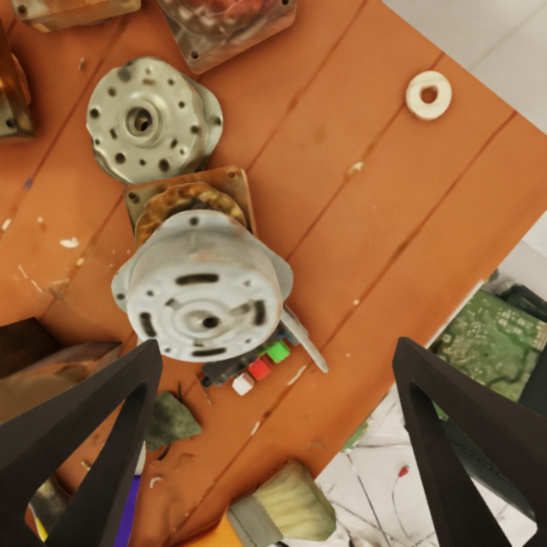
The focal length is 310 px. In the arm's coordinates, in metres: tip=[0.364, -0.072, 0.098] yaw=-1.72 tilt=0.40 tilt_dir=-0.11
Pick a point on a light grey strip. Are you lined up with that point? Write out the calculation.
Light grey strip: pixel (297, 328)
Going straight down, the gripper lands at: (278, 309)
Offset right in the picture ≈ 0.013 m
Offset up in the picture ≈ -0.023 m
Picture right, in the arm's axes = (cos(yaw), sin(yaw)) = (cos(-1.72), sin(-1.72)) = (-0.149, -0.989)
Picture up, in the arm's axes = (-sin(yaw), cos(yaw)) = (0.989, -0.149)
Move = offset right * picture right + offset up * picture up = 0.013 * (-0.149, -0.989) + (-0.023) * (0.989, -0.149) = (-0.025, -0.009) m
New position = tip + move = (0.364, -0.072) + (-0.025, -0.009) = (0.339, -0.081) m
Distance to move = sqrt((-0.025)^2 + (-0.009)^2) = 0.027 m
Lined up (within 0.02 m)? 0.027 >= 0.02, so no
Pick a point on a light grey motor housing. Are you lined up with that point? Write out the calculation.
Light grey motor housing: pixel (186, 269)
Going straight down, the gripper lands at: (278, 309)
Offset right in the picture ≈ -0.043 m
Offset up in the picture ≈ 0.025 m
Picture right, in the arm's axes = (cos(yaw), sin(yaw)) = (cos(-1.72), sin(-1.72)) = (-0.149, -0.989)
Picture up, in the arm's axes = (-sin(yaw), cos(yaw)) = (0.989, -0.149)
Move = offset right * picture right + offset up * picture up = -0.043 * (-0.149, -0.989) + 0.025 * (0.989, -0.149) = (0.031, 0.039) m
New position = tip + move = (0.364, -0.072) + (0.031, 0.039) = (0.395, -0.033) m
Distance to move = sqrt(0.031^2 + 0.039^2) = 0.050 m
Lined up (within 0.02 m)? 0.050 >= 0.02, so no
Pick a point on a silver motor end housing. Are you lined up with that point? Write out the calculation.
Silver motor end housing: pixel (142, 81)
Going straight down, the gripper lands at: (278, 309)
Offset right in the picture ≈ -0.085 m
Offset up in the picture ≈ 0.132 m
Picture right, in the arm's axes = (cos(yaw), sin(yaw)) = (cos(-1.72), sin(-1.72)) = (-0.149, -0.989)
Picture up, in the arm's axes = (-sin(yaw), cos(yaw)) = (0.989, -0.149)
Move = offset right * picture right + offset up * picture up = -0.085 * (-0.149, -0.989) + 0.132 * (0.989, -0.149) = (0.143, 0.064) m
New position = tip + move = (0.364, -0.072) + (0.143, 0.064) = (0.507, -0.008) m
Distance to move = sqrt(0.143^2 + 0.064^2) = 0.157 m
Lined up (within 0.02 m)? 0.157 >= 0.02, so no
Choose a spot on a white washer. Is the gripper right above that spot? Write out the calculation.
White washer: pixel (421, 108)
Going straight down, the gripper lands at: (278, 309)
Offset right in the picture ≈ 0.093 m
Offset up in the picture ≈ 0.124 m
Picture right, in the arm's axes = (cos(yaw), sin(yaw)) = (cos(-1.72), sin(-1.72)) = (-0.149, -0.989)
Picture up, in the arm's axes = (-sin(yaw), cos(yaw)) = (0.989, -0.149)
Move = offset right * picture right + offset up * picture up = 0.093 * (-0.149, -0.989) + 0.124 * (0.989, -0.149) = (0.109, -0.110) m
New position = tip + move = (0.364, -0.072) + (0.109, -0.110) = (0.473, -0.182) m
Distance to move = sqrt(0.109^2 + (-0.110)^2) = 0.155 m
Lined up (within 0.02 m)? 0.155 >= 0.02, so no
